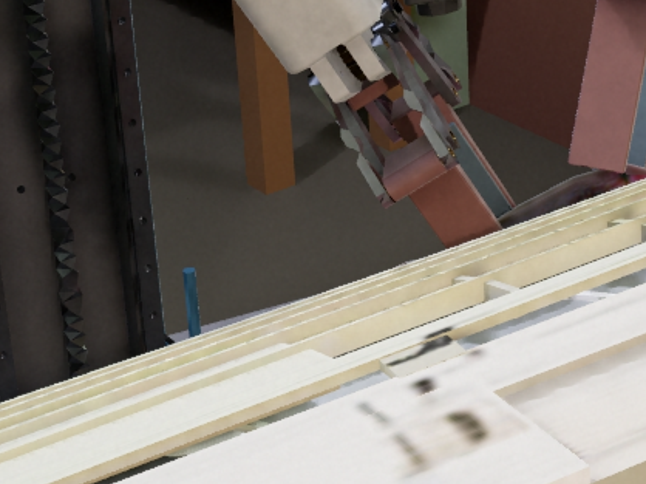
**nearer the camera? the surface at 509,450 or the surface at 19,245**
surface at 509,450

**What's the depth of the surface at 146,243 in this frame, in inches? Round it. Leave out the unit.**
63

**The surface at 436,348 and the surface at 608,207: which is further from the camera?**
surface at 608,207

**Work out how far the surface at 99,68 is from the camera's viewpoint. In inches, please. Round it. Leave out the unit.**
61

**From the surface at 365,393, how far is the surface at 608,207, in inches? Round it. Leave out the unit.**
5

